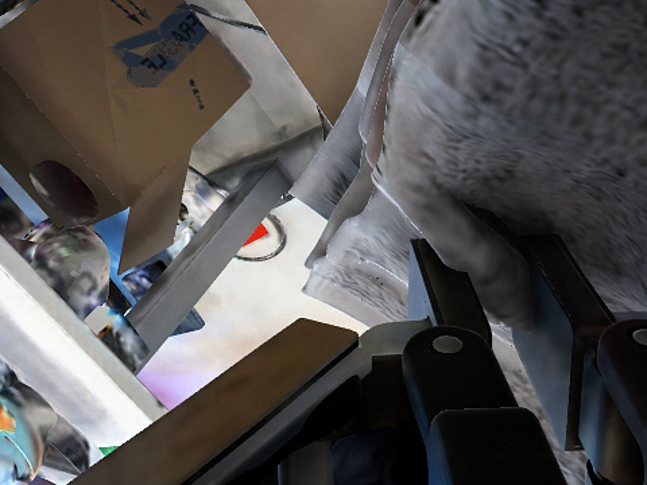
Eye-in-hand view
The camera is separated from the spot at (542,46) by twelve centimetres.
Along the camera's viewing axis, the spot at (496,45) is twelve centimetres out.
The range from the camera to the spot at (639,220) is fifteen centimetres.
